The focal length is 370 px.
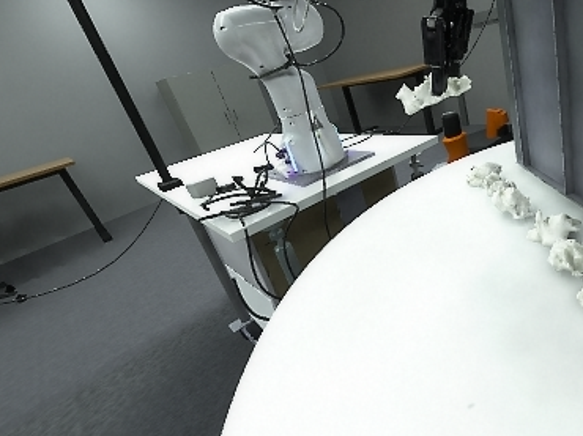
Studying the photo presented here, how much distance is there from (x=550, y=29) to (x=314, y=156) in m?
0.605

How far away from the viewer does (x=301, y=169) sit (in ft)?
3.137

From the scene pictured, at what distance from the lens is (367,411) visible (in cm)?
32.4

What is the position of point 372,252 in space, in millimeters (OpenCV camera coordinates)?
(137, 55, 569)

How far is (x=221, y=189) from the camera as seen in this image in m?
1.109

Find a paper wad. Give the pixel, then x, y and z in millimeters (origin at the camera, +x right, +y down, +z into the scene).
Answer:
[423,95], at (188, -173, 477)

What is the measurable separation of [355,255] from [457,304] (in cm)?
21.7

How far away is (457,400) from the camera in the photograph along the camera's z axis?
0.943ft

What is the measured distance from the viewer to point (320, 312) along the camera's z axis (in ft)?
1.596

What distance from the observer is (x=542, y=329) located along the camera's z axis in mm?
301

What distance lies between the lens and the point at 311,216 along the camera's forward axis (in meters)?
1.025

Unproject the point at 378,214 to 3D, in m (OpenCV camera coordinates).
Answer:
(0.179, -0.005, 0.689)

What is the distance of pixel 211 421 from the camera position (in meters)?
1.451
